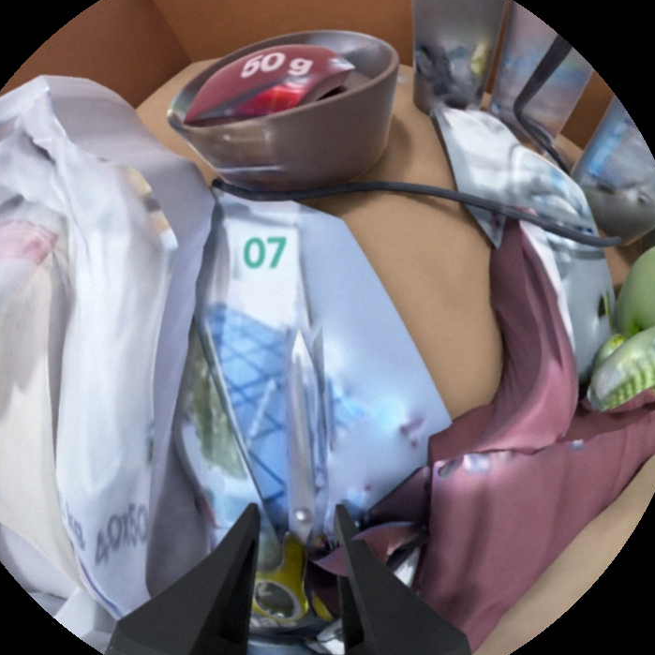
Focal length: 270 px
Left/right offset of the yellow handled scissors at pixel 312,421 with respect to the end effector (mm)? Tell me briefly.
=> About 7 mm right, I think.
In 3D, how far are the fingertips from the maroon fabric scrap (mm)? Answer in a sentence.
=> Distance is 116 mm.
Move the end effector until it points at pixel 121,121 — how far in each direction, sideways and vertical (mm)? Tell me briefly.
=> Just 89 mm left and 176 mm up.
If the hand keeps moving straight where it points, how far until the fingertips are level with the yellow handled scissors at pixel 312,421 (mm)? Tell me briefly.
=> The yellow handled scissors at pixel 312,421: 22 mm.
Are my fingertips within 50 mm of pixel 171,245? Yes or no?
=> no
Give me the depth of pixel 322,111. (in mm) Tell me briefly.
=> Maybe 81 mm.
How far does the arm still need to advance before the fingertips are even with pixel 121,121 (mm)? Tell me briefly.
=> 40 mm more.
Estimate how far pixel 322,111 sits to the left or right of the gripper tips. (in mm) Tell me briefly.
=> Roughly 11 mm right for pixel 322,111.
